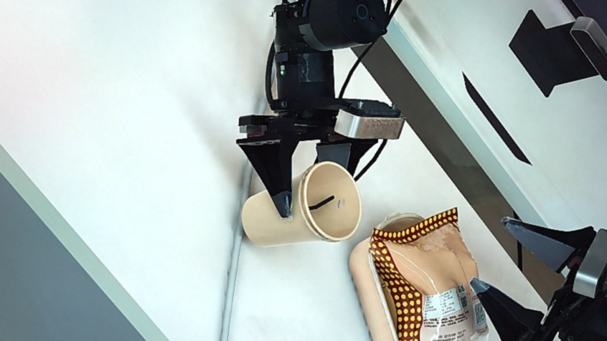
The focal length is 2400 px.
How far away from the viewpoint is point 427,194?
2.576 meters

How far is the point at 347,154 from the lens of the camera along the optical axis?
7.601 ft

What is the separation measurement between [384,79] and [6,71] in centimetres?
78.7

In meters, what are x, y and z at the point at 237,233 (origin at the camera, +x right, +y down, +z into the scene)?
(-0.064, 0.062, 2.350)

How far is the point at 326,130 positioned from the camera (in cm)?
228.8

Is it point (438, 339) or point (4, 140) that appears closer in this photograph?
point (4, 140)

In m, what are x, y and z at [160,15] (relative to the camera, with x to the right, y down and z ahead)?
(-0.140, -0.152, 2.341)

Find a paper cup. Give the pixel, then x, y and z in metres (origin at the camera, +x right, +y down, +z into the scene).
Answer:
(336, 220), at (0.032, 0.048, 2.315)

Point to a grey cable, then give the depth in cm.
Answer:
(232, 271), 233.4 cm

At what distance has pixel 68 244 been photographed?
1.743 metres

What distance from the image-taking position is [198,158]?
234.0 cm

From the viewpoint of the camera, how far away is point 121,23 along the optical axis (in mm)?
2302

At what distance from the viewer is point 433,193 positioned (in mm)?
2583

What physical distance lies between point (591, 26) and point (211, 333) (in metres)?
0.623

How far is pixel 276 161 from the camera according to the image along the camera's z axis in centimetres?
227.0

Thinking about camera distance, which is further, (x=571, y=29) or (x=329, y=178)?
(x=571, y=29)

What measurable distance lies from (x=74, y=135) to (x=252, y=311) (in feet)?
0.874

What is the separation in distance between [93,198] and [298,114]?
0.214m

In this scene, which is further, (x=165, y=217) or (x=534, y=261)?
(x=534, y=261)
